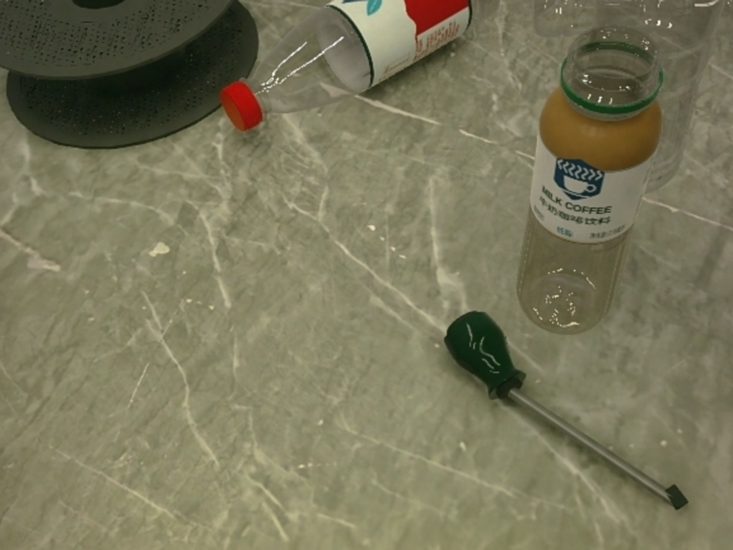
- Depth reading at the long screwdriver near [475, 331]? Answer in inches. Number only.
= 17.8
- Determine whether the spot at pixel [512, 301] is positioned at a distance of less than 50 inches from the camera.
= yes
- depth from camera for the clear bottle near [369, 32]
Answer in inches. Number only.
= 22.7
